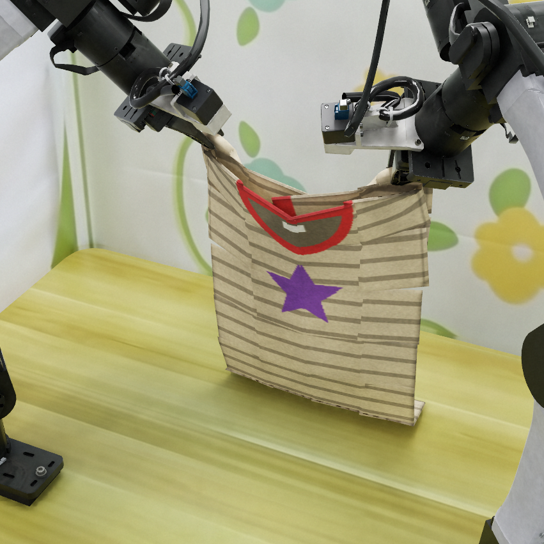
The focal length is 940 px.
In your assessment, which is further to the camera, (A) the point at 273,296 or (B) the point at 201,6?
(A) the point at 273,296

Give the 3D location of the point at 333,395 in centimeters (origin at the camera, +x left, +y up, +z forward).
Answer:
(-8.0, -16.1, 121.4)

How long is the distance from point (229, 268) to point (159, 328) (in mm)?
292

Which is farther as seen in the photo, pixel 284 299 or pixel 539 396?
pixel 284 299

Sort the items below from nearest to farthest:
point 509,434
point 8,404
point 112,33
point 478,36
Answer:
point 478,36 < point 112,33 < point 8,404 < point 509,434

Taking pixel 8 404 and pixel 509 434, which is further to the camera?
pixel 509 434

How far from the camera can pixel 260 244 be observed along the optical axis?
3.570 feet

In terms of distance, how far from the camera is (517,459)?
1176 millimetres

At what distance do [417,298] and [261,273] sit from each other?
18.8 cm

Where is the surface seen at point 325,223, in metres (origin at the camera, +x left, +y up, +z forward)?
(-0.057, 0.052, 1.008)

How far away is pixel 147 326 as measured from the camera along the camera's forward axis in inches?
55.58

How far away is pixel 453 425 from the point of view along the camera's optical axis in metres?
1.23

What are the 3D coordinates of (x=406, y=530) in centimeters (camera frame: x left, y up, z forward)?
(-15.7, -30.0, 107.8)

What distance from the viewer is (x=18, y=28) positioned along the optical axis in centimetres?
87.8

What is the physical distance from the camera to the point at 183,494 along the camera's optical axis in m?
1.12

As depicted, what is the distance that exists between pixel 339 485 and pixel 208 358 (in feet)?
1.00

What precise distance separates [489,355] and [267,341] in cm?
36.2

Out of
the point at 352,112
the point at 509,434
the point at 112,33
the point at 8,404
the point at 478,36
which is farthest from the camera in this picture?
the point at 509,434

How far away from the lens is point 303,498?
3.673 ft

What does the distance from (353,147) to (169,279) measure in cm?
70.6

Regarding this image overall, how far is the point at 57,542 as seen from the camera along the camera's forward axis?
1.06m

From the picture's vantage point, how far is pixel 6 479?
111.1 centimetres

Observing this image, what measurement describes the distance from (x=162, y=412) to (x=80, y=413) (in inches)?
4.34
